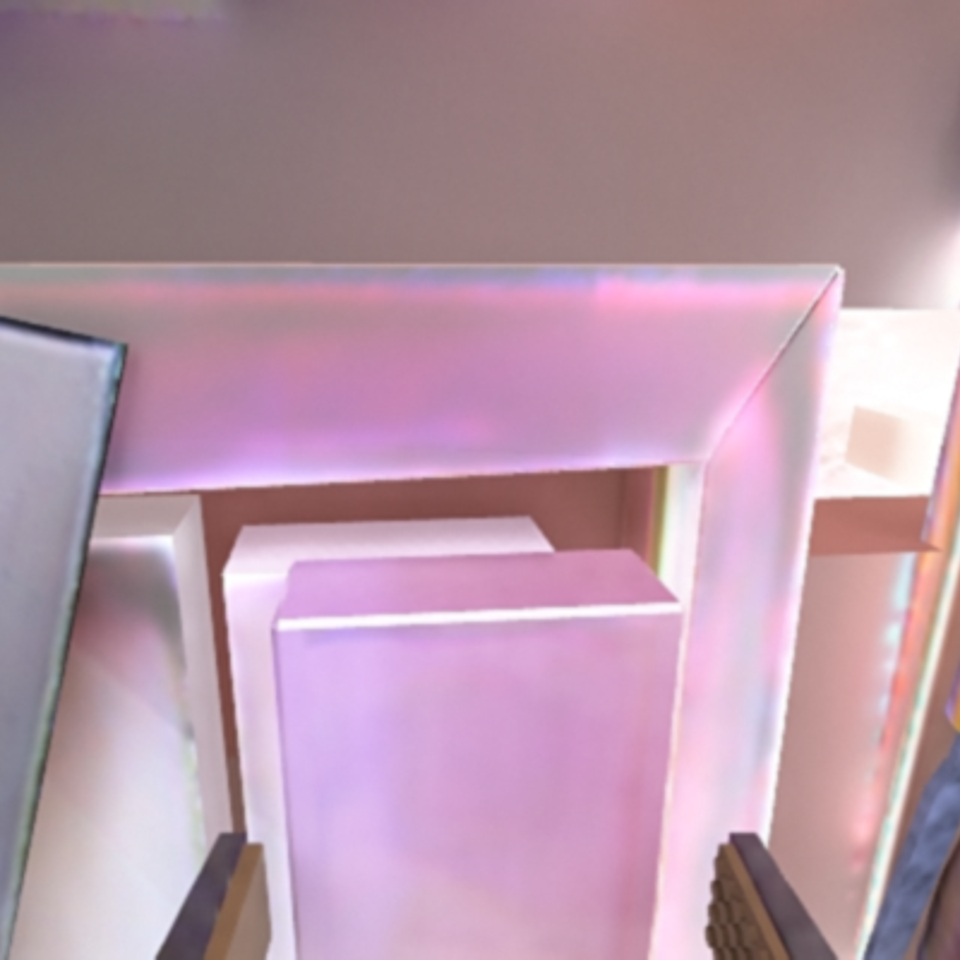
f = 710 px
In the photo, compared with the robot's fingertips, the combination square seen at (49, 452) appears higher.
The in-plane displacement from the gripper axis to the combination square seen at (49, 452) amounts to 75 millimetres left and 70 millimetres up.
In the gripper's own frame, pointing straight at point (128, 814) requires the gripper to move down.
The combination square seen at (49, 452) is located 103 millimetres from the end effector's fingertips.
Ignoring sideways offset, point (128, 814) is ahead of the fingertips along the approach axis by 19 millimetres.
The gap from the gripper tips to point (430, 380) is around 84 millimetres.
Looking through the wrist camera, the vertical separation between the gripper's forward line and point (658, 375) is 80 millimetres up.
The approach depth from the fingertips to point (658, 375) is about 27 millimetres.
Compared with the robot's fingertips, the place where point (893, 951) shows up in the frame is lower.
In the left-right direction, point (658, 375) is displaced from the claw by 33 millimetres right.
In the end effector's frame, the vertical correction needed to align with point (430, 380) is 80 millimetres up.
